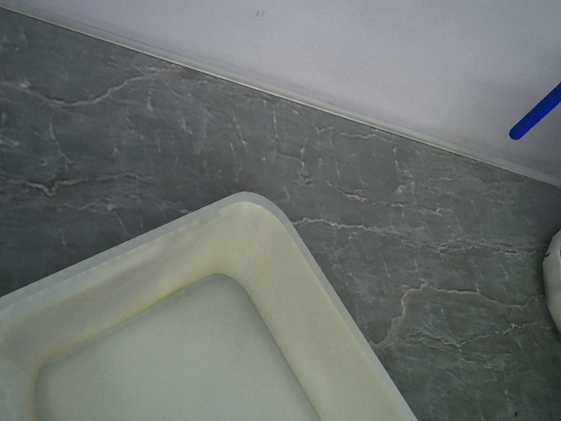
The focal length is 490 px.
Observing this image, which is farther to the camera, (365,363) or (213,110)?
(213,110)

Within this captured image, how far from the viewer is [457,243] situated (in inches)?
14.12

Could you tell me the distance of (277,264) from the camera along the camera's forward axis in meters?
0.255

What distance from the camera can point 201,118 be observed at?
0.348 m

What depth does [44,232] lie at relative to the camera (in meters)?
0.277

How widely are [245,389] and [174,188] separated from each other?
0.429 feet

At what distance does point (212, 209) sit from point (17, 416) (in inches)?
4.57

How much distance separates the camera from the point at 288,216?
1.078 ft

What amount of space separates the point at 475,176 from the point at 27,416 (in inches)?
13.53

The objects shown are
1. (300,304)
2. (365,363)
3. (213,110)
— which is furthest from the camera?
(213,110)

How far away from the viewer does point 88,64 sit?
343mm

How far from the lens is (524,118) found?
18.1cm

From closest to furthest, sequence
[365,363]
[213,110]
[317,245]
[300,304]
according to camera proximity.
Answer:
[365,363], [300,304], [317,245], [213,110]

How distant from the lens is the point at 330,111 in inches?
15.88

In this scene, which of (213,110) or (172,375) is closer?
(172,375)

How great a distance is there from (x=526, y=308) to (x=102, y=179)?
299mm

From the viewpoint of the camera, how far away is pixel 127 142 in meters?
0.322

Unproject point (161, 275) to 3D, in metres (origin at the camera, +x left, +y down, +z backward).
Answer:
(0.060, 0.033, -0.248)

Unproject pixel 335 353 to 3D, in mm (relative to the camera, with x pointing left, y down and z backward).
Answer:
(-26, 69, -237)

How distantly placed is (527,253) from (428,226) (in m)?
0.083

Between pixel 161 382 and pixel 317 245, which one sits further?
pixel 317 245

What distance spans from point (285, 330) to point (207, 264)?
0.182ft

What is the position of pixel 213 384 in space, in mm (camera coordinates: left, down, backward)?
(35, 91, -258)
